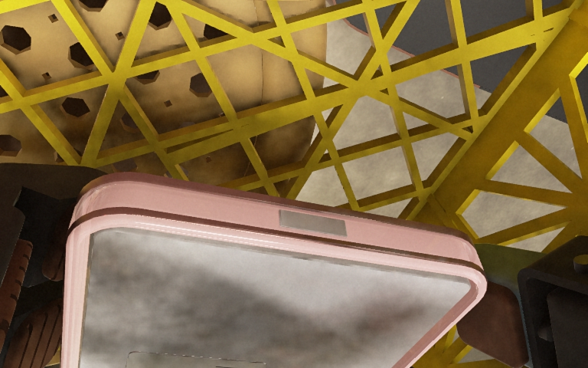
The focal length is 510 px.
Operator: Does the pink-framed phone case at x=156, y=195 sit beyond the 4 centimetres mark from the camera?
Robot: yes
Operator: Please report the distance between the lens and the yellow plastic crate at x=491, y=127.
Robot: 16.9 centimetres
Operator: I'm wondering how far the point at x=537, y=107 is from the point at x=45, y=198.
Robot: 13.7 centimetres
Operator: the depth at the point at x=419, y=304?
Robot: 10.8 centimetres
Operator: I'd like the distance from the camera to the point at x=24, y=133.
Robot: 15.0 centimetres
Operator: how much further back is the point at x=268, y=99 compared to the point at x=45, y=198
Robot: 6.3 centimetres
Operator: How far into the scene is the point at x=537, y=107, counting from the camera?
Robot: 15.5 centimetres
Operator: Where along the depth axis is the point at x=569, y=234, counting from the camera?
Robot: 13.7 centimetres
